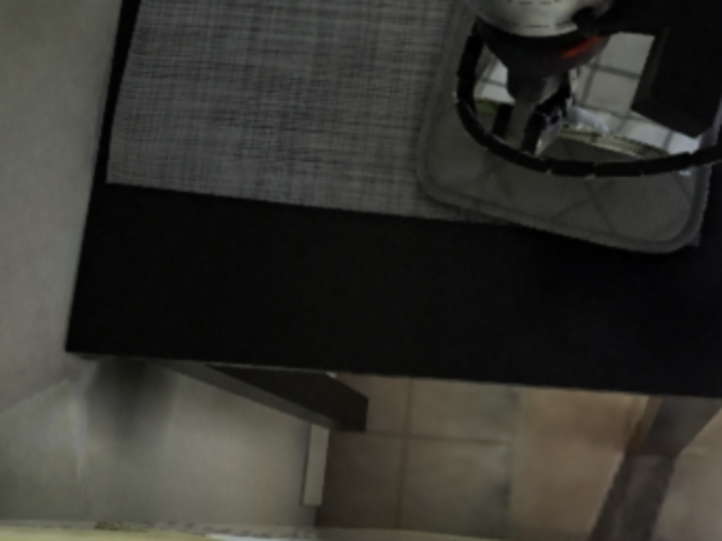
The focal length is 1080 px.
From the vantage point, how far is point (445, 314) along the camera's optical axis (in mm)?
771

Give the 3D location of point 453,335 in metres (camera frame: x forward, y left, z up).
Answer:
(0.766, -0.066, -0.046)

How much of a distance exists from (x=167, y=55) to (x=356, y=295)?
0.792 feet

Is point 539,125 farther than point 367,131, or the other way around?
point 367,131

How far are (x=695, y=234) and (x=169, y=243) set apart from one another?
1.260 feet

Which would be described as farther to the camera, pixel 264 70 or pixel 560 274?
pixel 264 70

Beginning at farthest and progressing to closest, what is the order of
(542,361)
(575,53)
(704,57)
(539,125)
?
1. (542,361)
2. (539,125)
3. (575,53)
4. (704,57)

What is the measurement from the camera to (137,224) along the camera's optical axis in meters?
0.839

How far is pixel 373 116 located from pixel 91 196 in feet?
0.723

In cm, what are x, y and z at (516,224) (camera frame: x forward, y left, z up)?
(77.3, -11.2, 3.4)

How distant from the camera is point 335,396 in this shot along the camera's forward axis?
4.427 ft

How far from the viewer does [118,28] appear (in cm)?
88.1

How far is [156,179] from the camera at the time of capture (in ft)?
2.759

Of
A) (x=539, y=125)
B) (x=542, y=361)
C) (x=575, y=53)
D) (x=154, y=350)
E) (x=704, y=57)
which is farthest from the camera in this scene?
(x=154, y=350)

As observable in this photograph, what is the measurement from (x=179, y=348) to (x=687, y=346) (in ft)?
1.194

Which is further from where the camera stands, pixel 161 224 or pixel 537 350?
pixel 161 224

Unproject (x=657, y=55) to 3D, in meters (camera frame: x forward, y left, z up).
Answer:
(0.481, -0.133, 0.097)

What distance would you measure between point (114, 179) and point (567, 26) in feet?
1.483

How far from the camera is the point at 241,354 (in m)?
0.797

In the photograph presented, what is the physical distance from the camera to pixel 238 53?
852 mm

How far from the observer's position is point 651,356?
2.398ft

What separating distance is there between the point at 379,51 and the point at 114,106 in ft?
0.678

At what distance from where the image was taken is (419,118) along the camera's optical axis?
0.808 metres
